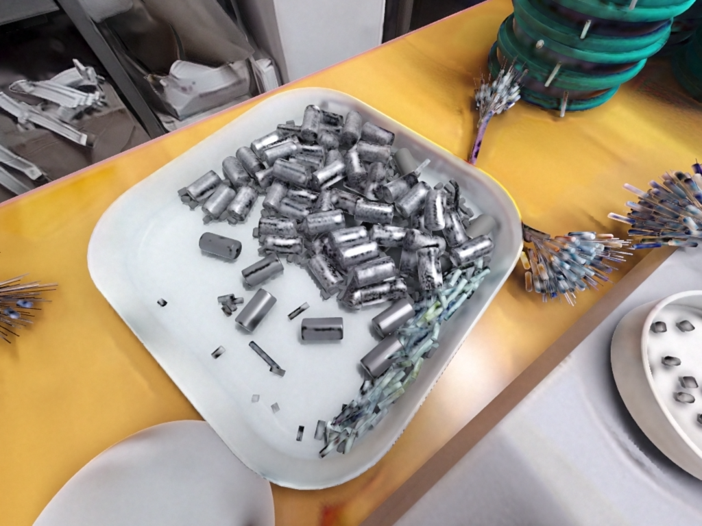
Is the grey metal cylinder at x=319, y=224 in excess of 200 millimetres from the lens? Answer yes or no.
No.
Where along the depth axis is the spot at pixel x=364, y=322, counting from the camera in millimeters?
109
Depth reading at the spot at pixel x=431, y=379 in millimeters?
86
